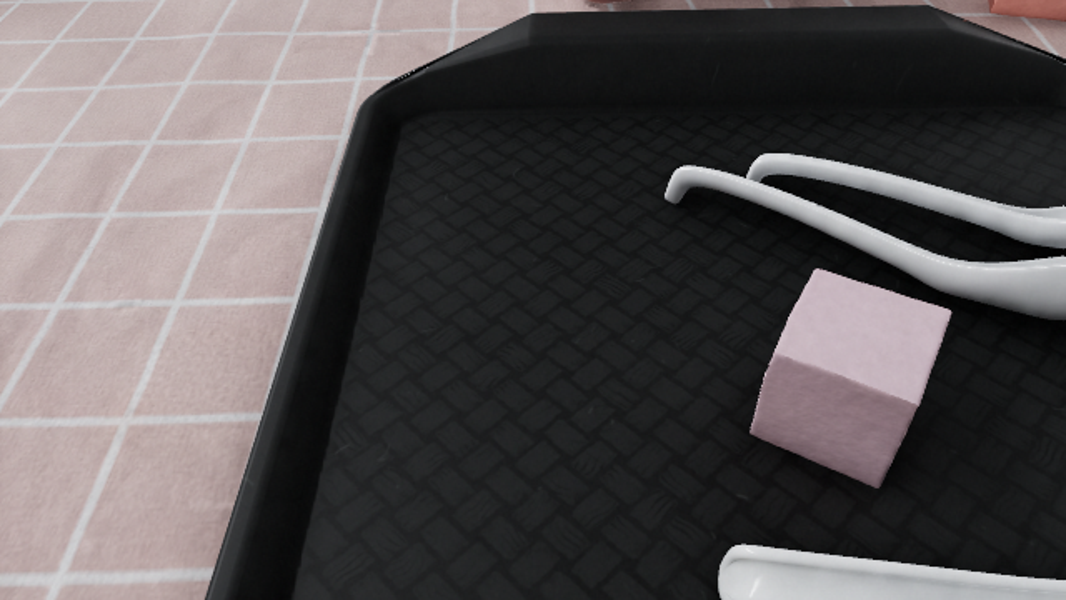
I'm curious how long the pink cube at (860,379) is. In centimeters, please.
4.7cm.

From where this photo was taken, how far away is the white spoon at (1035,279) (centimeters)?
22.4cm.

